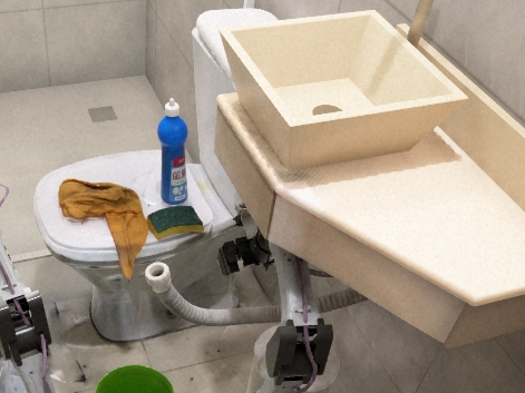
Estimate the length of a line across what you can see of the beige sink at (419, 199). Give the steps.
Actual size: about 61.1 cm
Edges: (286, 20), (516, 330)
Size in pixels = sqrt((516 - 286)^2 + (330 - 20)^2) = 386 px
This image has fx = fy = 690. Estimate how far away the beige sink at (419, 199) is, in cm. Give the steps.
Distance = focal length * actual size / size in pixels = 690 * 61.1 / 386 = 109.2 cm
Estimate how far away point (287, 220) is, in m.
1.070
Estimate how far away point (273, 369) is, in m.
1.178
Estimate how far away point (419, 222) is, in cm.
99.1
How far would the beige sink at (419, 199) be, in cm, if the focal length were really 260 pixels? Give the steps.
Distance = focal length * actual size / size in pixels = 260 * 61.1 / 386 = 41.2 cm
